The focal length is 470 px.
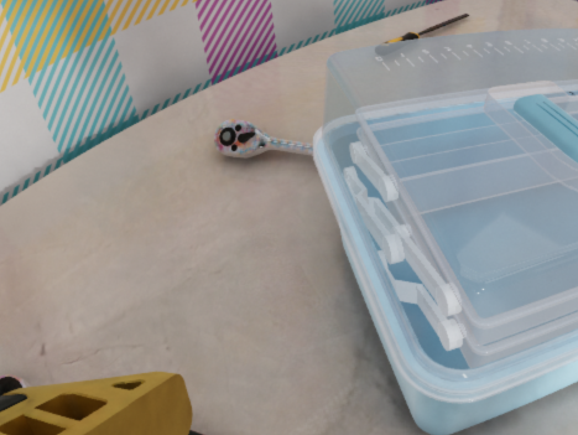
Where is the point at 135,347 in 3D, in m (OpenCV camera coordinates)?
(-0.087, 0.069, 0.245)

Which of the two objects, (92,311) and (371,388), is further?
(92,311)

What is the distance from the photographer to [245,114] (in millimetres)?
401

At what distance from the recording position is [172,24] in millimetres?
432

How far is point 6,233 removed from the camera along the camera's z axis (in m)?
0.339

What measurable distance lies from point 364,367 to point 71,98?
1.177 ft

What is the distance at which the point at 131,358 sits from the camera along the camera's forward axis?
0.240m

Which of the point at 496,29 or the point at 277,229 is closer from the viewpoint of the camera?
the point at 277,229

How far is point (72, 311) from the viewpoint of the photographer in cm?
27.1

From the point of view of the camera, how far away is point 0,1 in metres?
0.320

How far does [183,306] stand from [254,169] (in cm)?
12.2

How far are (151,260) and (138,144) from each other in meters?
0.143

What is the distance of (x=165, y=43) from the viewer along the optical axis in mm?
439

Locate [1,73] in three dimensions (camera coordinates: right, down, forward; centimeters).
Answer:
(-25.7, -12.4, 35.2)

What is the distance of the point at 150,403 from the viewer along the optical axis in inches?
3.38

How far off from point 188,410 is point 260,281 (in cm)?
16.4
